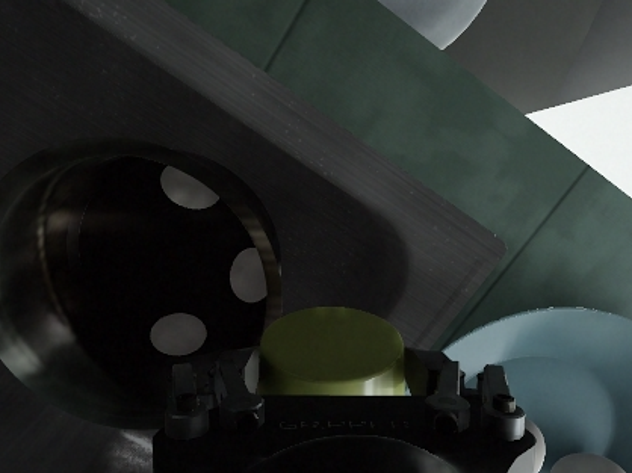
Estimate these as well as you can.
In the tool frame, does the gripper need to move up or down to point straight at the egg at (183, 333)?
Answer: down
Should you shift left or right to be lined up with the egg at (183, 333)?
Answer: left
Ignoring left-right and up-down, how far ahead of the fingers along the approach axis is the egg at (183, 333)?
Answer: 20.7 cm
